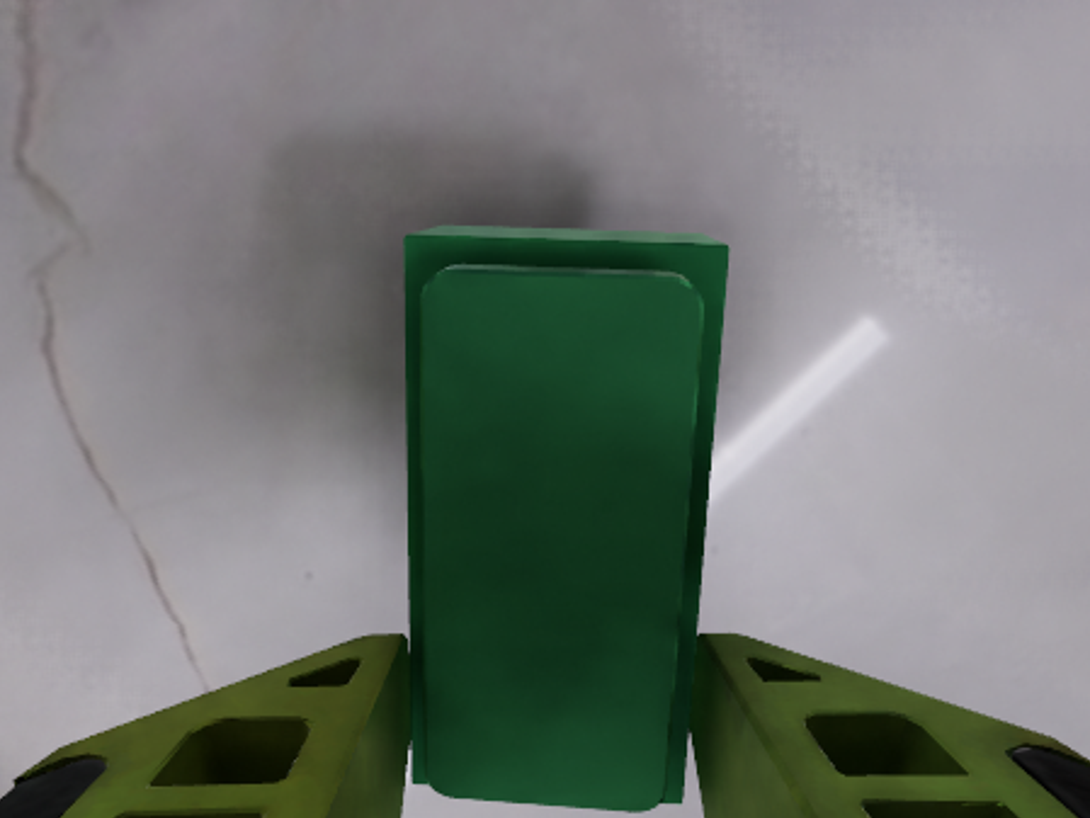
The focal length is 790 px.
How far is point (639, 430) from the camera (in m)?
0.08
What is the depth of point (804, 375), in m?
0.12
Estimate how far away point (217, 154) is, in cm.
10.8
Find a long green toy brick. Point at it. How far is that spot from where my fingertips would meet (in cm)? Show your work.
Where the fingertips would meet: at (548, 658), depth ≈ 9.8 cm
Long green toy brick: at (586, 571), depth ≈ 8.0 cm
Ahead = object depth - fingertip depth = 8.0 - 9.8 = -1.8 cm
Right of the fingertips ≈ 0.4 cm
Down from the fingertips ≈ -1.5 cm
Straight-line distance = √(ahead² + right² + down²) = √((-1.8)² + 0.4² + (-1.5)²) = 2.4 cm
